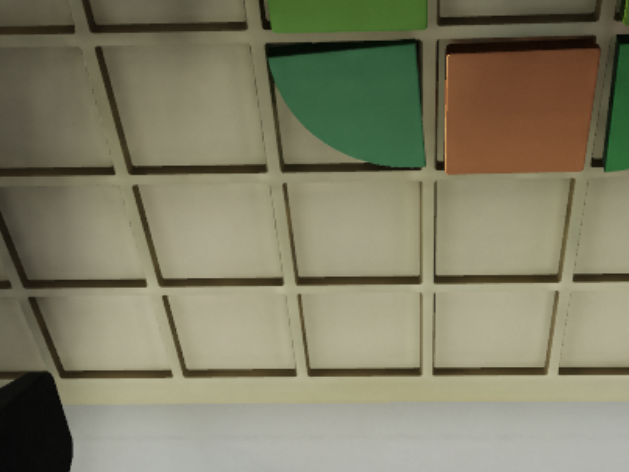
Would a 20 cm advance of the TCP along its approach vector fall short of the orange square at pixel (554, 89)? Return a boolean.
Answer:
false
Would a 3 cm advance of the TCP along its approach vector fall short of the green quarter round tile at pixel (384, 94)? Return a boolean.
Answer:
true
Would a 15 cm advance of the TCP along its approach vector fall short of the surface at (576, 269)? Return a boolean.
Answer:
false
Would a 11 cm advance of the TCP along its approach vector fall short of the surface at (495, 289)? Return a boolean.
Answer:
false
Camera view: the orange square at pixel (554, 89) left or right of the gripper?
Answer:
right
